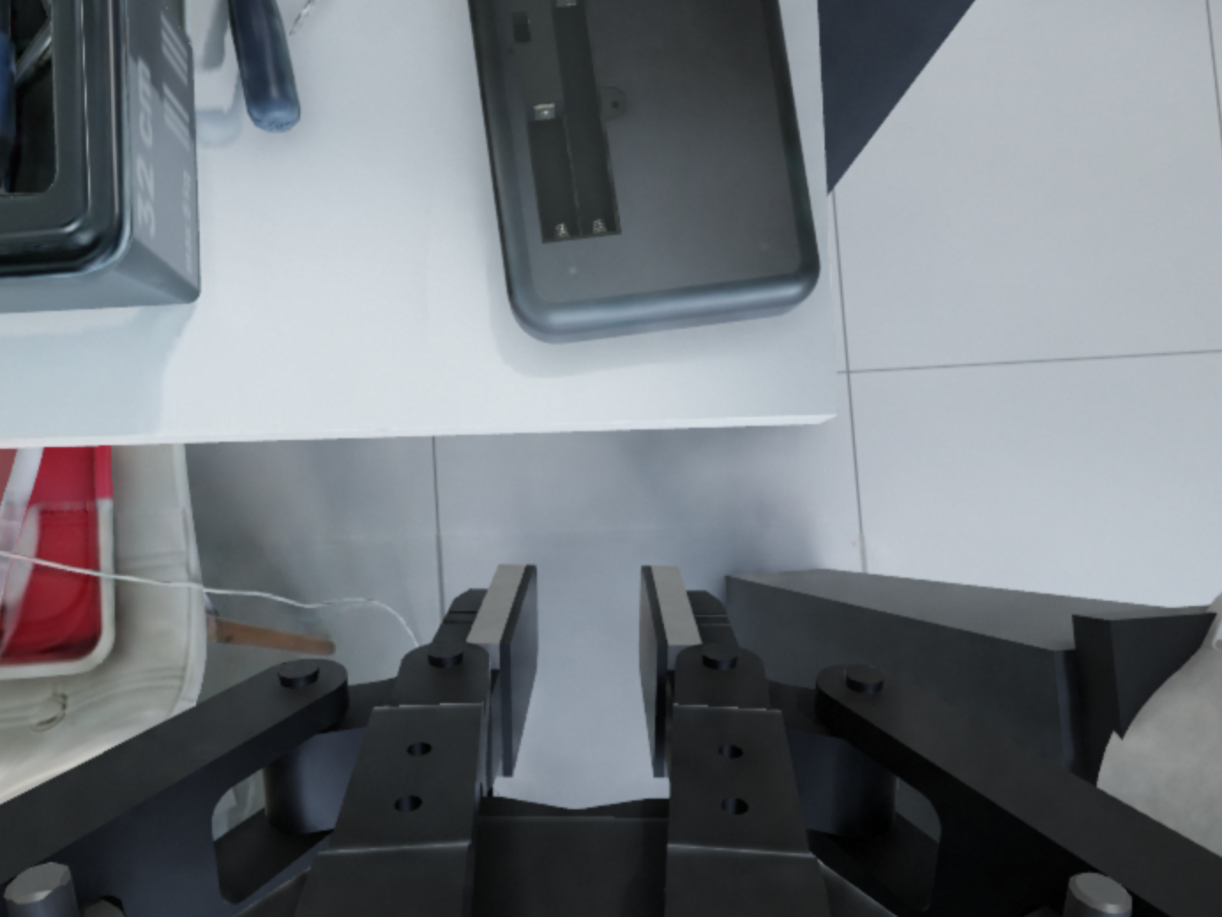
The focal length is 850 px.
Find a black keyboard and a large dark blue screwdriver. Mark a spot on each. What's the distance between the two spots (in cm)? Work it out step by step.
Black keyboard: pixel (675, 85), depth ≈ 34.8 cm
Large dark blue screwdriver: pixel (260, 27), depth ≈ 35.3 cm
Difference in the image plane ≈ 17.4 cm
Depth difference = 35.3 - 34.8 = 0.5 cm
Straight-line distance = √(difference in the image plane² + depth difference²) = √(17.4² + 0.5²) = 17.4 cm
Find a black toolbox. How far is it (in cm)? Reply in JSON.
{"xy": [156, 200], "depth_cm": 32.0}
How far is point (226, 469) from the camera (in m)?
1.149
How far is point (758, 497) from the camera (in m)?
1.177
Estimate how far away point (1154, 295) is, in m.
1.220
